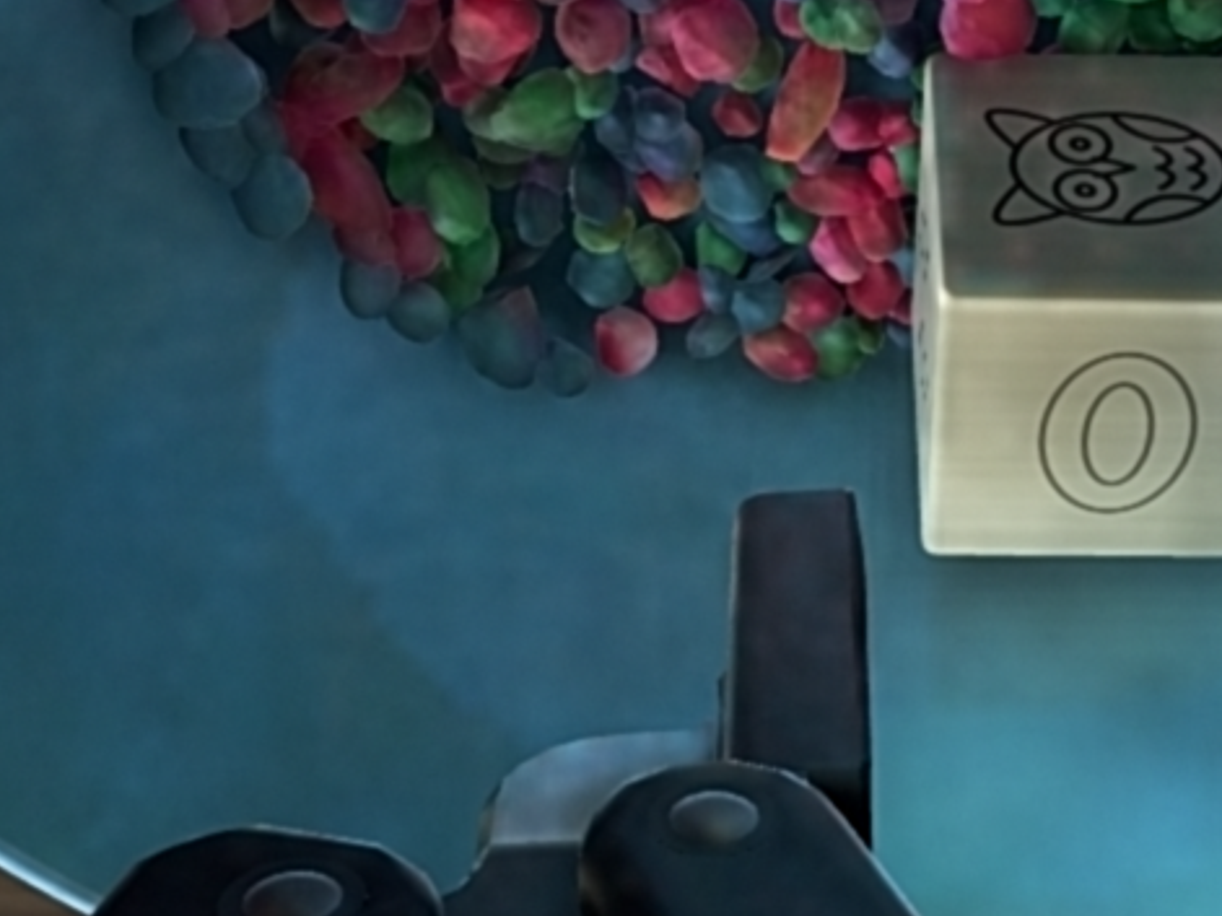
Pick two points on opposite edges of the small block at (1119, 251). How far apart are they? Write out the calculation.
True size ≈ 4.1 cm
Edge pixels: (1116, 555), (1122, 54)
Size in the image = √((1122 - 1116)² + (555 - 54)²) = 501 px
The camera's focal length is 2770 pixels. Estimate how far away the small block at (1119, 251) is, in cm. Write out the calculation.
Depth = focal length · true size / size in the image = 2770 · 4.1 / 501 = 22.7 cm
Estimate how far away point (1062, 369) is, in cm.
21.3
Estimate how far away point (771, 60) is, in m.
0.232
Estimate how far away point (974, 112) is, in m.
0.221
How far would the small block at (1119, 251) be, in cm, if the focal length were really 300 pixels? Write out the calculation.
Depth = focal length · true size / size in the image = 300 · 4.1 / 501 = 2.5 cm
